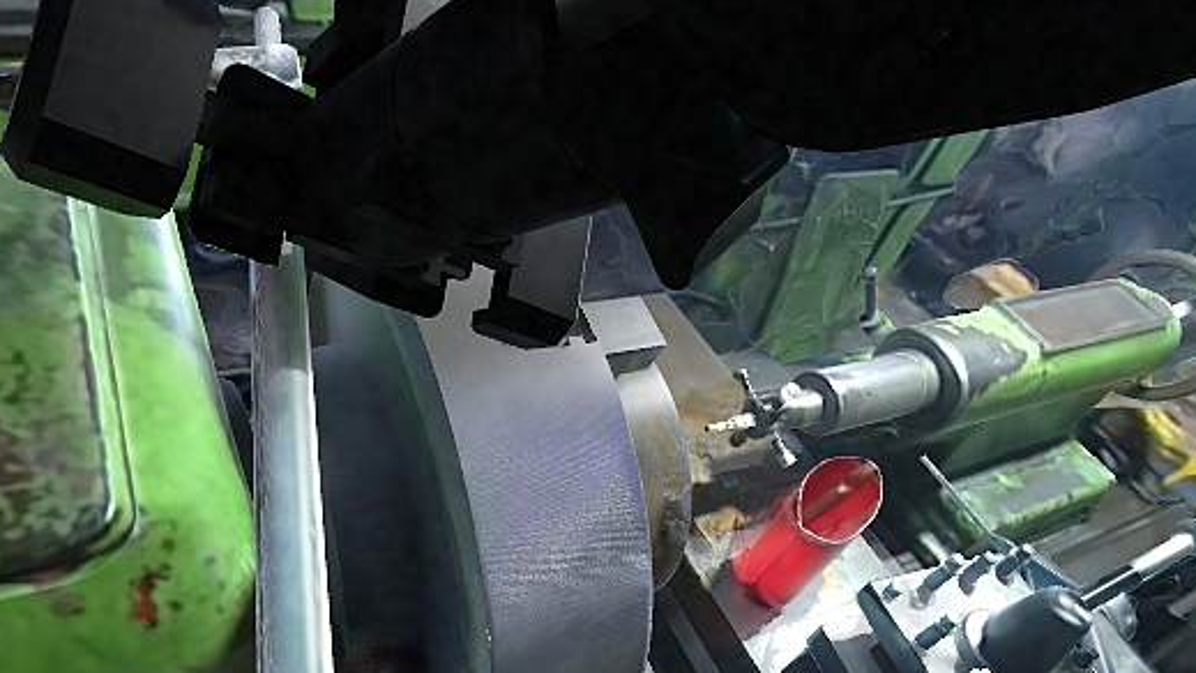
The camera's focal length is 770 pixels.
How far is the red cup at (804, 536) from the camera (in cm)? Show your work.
Actual size ≈ 16.4 cm
Endpoints: (748, 599), (870, 463)
Size in the image = √((870 − 748)² + (599 − 463)²) = 183 px
Distance from the camera = focal length × actual size / size in the image = 770 × 16.4 / 183 = 69.0 cm
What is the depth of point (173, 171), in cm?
20.0
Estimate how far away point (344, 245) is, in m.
0.226
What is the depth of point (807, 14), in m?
0.104
